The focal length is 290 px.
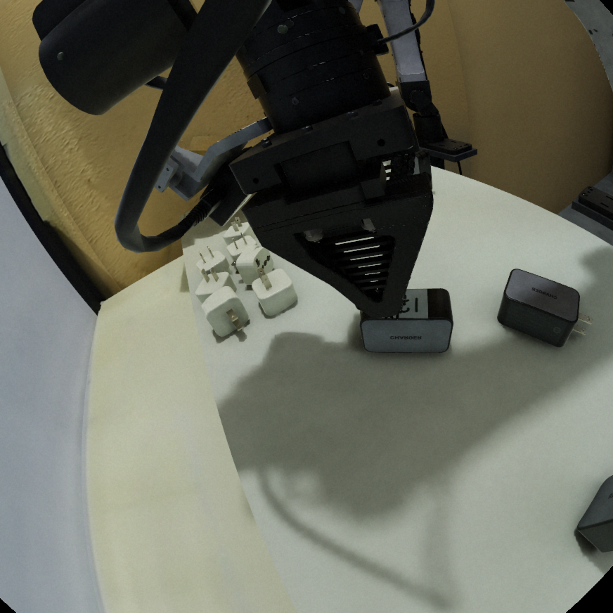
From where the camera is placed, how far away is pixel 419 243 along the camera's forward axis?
3.84 inches

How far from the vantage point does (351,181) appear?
0.287 feet

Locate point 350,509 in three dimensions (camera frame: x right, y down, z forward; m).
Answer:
(0.028, 0.121, 0.145)

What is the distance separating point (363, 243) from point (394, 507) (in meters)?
0.148

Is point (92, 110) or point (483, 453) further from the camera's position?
point (483, 453)

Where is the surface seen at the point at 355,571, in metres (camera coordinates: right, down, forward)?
(0.030, 0.149, 0.115)

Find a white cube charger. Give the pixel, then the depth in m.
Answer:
[269,288], 0.275 m

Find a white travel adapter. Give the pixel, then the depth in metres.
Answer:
[230,309], 0.266 metres

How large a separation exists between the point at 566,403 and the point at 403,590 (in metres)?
0.158

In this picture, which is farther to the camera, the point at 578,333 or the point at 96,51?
the point at 578,333

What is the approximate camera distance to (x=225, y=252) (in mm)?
405

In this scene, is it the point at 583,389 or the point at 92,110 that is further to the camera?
the point at 583,389

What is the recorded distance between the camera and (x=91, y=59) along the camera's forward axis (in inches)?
2.35

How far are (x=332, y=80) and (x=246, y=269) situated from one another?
0.239 m

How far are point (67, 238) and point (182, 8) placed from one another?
68.6 cm

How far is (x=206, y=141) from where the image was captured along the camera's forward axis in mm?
513

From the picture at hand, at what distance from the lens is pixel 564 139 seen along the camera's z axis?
0.996 meters

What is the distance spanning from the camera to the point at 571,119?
0.933 m

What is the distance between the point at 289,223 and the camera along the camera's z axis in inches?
3.90
